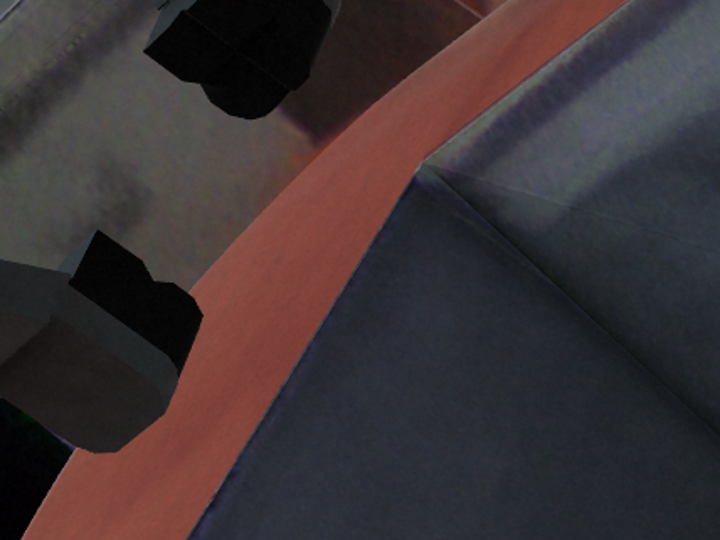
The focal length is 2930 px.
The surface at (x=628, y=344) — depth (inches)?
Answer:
24.5
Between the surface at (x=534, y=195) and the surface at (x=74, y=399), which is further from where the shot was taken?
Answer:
surface at (x=534, y=195)
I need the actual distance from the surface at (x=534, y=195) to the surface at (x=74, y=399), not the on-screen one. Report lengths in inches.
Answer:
11.1
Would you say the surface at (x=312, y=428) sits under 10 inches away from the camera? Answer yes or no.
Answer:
no
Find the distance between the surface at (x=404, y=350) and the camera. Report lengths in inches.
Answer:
23.1
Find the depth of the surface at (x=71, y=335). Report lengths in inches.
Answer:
12.9
